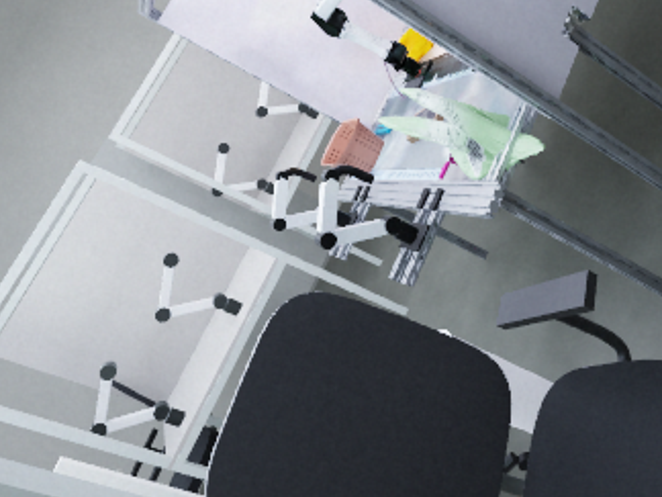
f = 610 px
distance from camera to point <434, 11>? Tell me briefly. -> Approximately 4.4ft.
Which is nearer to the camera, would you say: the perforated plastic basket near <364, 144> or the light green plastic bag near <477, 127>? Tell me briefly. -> The light green plastic bag.
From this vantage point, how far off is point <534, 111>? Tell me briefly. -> About 4.9ft.
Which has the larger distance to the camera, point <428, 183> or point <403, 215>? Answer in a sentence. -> I'd go with point <403, 215>.
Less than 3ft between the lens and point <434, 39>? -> No.
